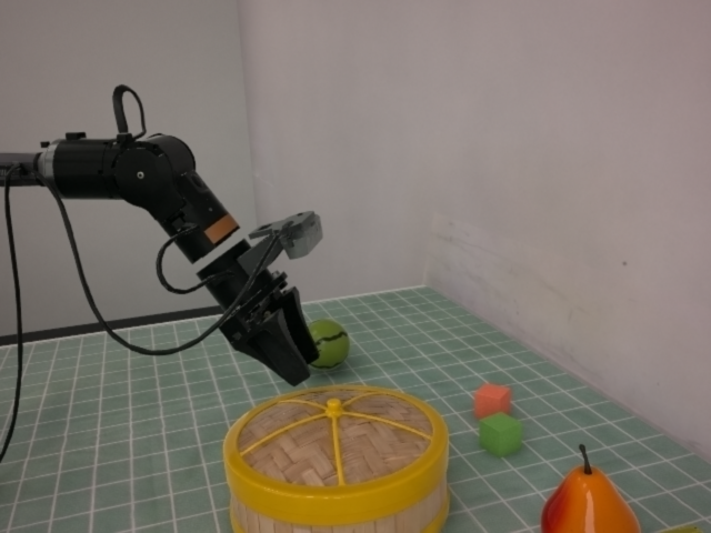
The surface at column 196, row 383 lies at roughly 995 mm from the camera.
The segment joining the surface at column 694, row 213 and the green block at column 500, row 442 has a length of 319 mm.
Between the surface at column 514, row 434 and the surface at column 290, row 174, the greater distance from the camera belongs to the surface at column 290, row 174.
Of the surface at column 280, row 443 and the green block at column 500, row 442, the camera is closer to the surface at column 280, row 443.
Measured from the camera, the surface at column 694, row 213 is 718 mm away.
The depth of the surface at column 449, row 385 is 944 mm.
